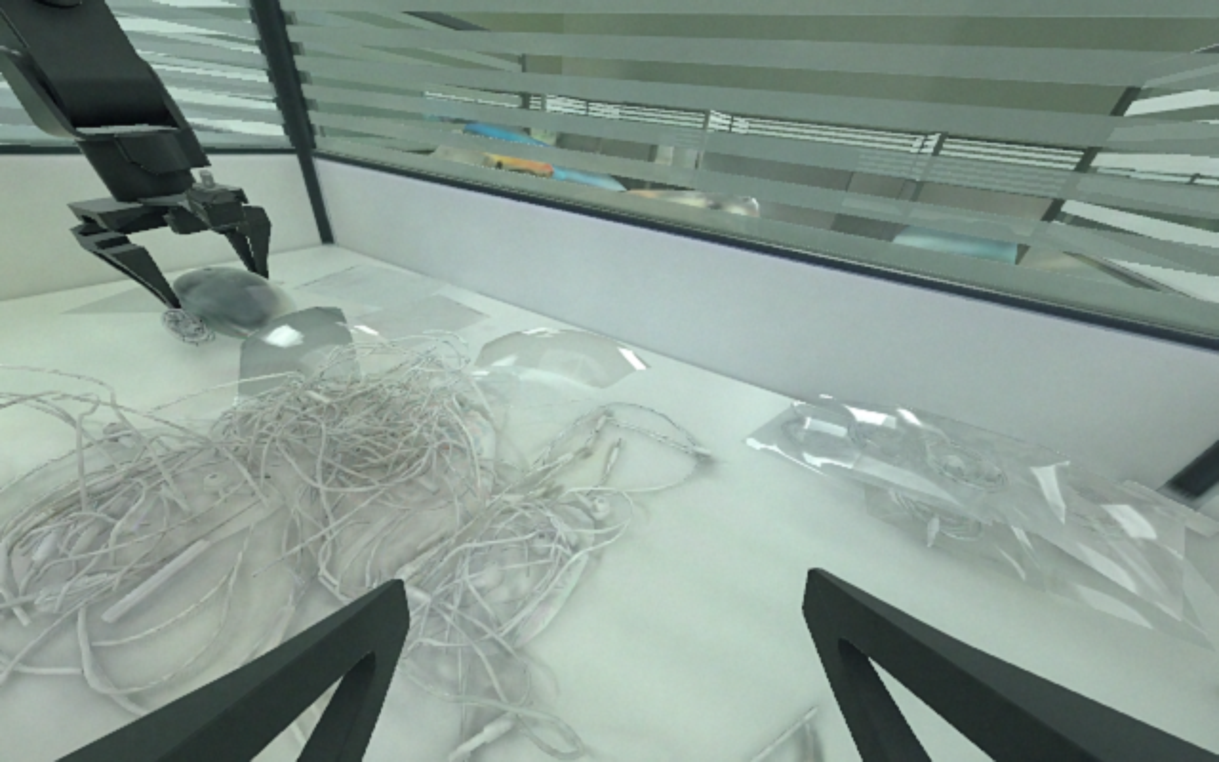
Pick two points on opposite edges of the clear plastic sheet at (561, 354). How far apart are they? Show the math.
Physical size ~ 16.2 cm
Edge pixels: (489, 342), (643, 368)
Size in pixels = sqrt((643 - 489)**2 + (368 - 342)**2) = 156 px
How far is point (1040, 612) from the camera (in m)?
0.23
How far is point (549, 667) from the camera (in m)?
0.18
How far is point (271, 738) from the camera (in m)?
0.06
